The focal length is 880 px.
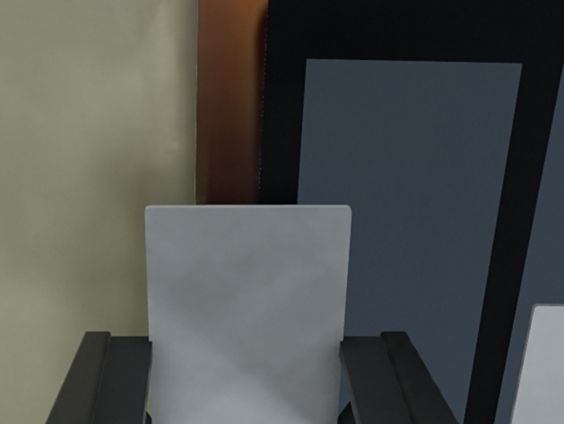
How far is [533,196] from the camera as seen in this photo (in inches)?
7.14

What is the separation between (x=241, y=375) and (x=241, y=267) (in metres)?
0.02

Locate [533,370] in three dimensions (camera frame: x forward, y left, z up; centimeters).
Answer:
(19.1, -5.3, -3.4)

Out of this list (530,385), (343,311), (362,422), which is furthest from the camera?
(530,385)

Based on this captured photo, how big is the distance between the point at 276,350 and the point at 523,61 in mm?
71

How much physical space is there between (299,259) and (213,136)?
0.04 metres

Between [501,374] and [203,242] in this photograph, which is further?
[501,374]

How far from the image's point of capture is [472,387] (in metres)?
0.20

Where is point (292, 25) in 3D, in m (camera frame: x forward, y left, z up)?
(0.165, -0.002, 0.034)

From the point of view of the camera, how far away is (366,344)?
0.15 meters

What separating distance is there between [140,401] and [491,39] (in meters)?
0.09

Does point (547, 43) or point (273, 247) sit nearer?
point (273, 247)

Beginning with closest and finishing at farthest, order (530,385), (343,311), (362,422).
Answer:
(362,422) → (343,311) → (530,385)

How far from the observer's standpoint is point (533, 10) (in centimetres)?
16.8

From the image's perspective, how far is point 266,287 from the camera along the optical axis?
0.15 meters

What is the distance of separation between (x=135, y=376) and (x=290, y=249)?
0.109 ft

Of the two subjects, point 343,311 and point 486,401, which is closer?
point 343,311

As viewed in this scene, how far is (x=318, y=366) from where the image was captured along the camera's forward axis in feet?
0.52

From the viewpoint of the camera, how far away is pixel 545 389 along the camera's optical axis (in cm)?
19.3

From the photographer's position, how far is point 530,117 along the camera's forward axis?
0.575 feet

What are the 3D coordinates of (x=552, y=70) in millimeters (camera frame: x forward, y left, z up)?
(172, -51, 26)

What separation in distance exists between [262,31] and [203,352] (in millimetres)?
60

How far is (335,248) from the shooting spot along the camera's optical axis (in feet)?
0.49
